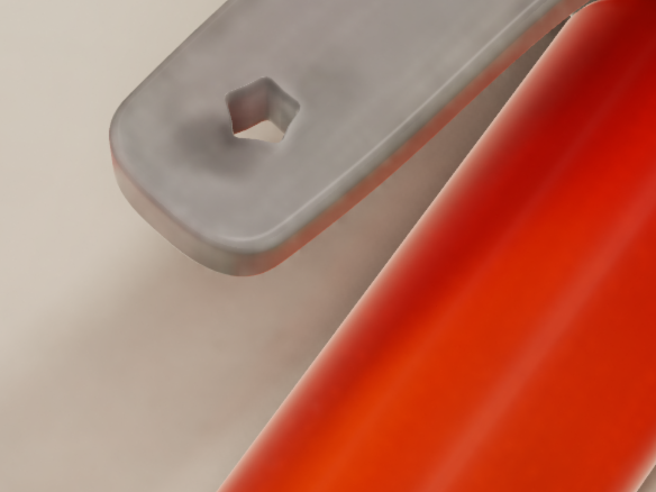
Distance from camera to the point at (424, 347): does it exceed 130 cm? Answer yes or no.

no

How much distance separates the camera from the point at (153, 278)? Round it.

57 cm

Give me the range from the camera to the point at (380, 193). Round it.

58 cm

Depth reading at the point at (70, 379)? Round it.

56 cm

If I drew a straight line from the point at (153, 278) to the point at (424, 347), how long would it be? Round it.

6 cm

How far back from the lens is the point at (46, 48)? Round it.

58 cm

Estimate the distance that separates the point at (46, 48) and the point at (380, 193). Round it.

4 cm

